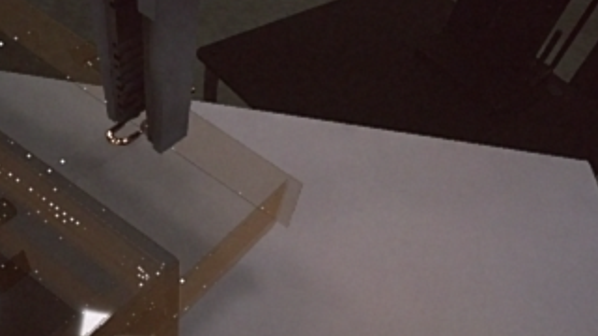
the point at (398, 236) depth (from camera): 295 mm
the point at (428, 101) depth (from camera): 797 mm
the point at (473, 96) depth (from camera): 811 mm
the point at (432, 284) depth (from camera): 278 mm
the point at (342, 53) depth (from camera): 834 mm
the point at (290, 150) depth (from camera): 323 mm
